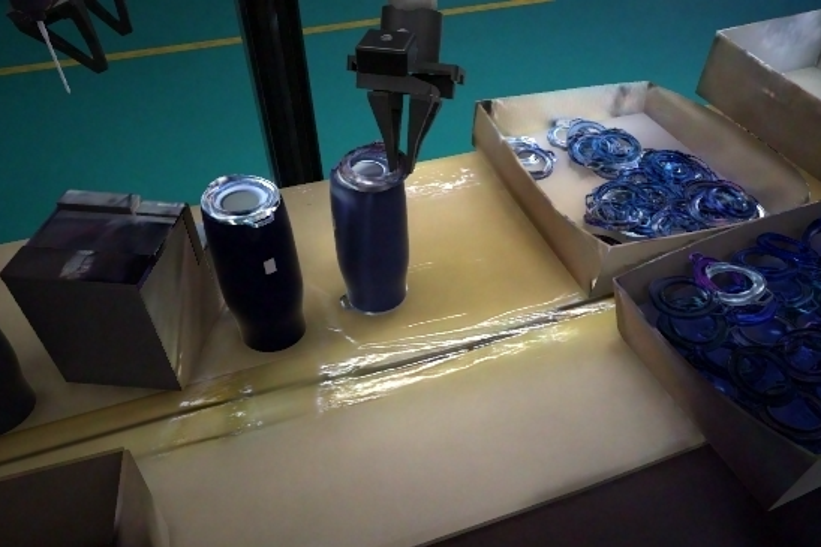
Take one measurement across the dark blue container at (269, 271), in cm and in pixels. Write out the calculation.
Real size ≈ 7.9 cm
Edges: (218, 283), (299, 265)
Size in pixels = √((299 − 218)² + (283 − 265)²) = 83 px
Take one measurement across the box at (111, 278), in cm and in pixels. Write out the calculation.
Real size ≈ 19.3 cm
Edges: (104, 385), (118, 193)
Size in pixels = √((118 − 104)² + (385 − 193)²) = 193 px
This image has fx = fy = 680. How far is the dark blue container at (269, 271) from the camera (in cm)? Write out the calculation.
Distance = focal length × real size ÷ size in pixels = 680 × 7.9 ÷ 83 = 64.7 cm
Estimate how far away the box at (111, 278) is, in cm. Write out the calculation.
Distance = focal length × real size ÷ size in pixels = 680 × 19.3 ÷ 193 = 68.0 cm
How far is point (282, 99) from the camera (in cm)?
130.5
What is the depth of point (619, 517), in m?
0.617
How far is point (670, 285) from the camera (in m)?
0.740
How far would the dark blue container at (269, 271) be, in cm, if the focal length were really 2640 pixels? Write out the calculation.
Distance = focal length × real size ÷ size in pixels = 2640 × 7.9 ÷ 83 = 251.3 cm
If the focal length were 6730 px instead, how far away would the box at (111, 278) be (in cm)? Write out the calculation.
Distance = focal length × real size ÷ size in pixels = 6730 × 19.3 ÷ 193 = 673.0 cm
